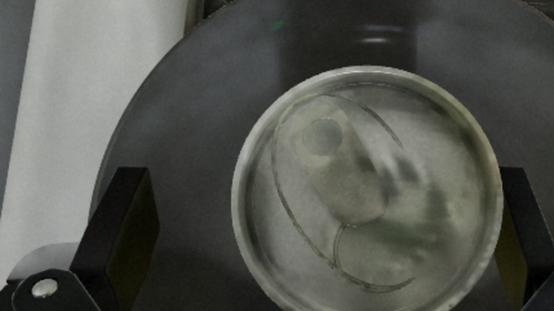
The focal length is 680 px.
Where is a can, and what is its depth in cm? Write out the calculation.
Pixel: (371, 239)
Endpoints: (231, 202), (503, 202)
Span in pixels = 503 − 231 = 272 px
Real span ≈ 5.4 cm
Depth = focal length × real span ÷ span in pixels = 680 × 5.4 ÷ 272 = 13.5 cm
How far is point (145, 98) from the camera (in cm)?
25.0
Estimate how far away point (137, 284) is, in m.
0.155
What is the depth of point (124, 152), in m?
0.249
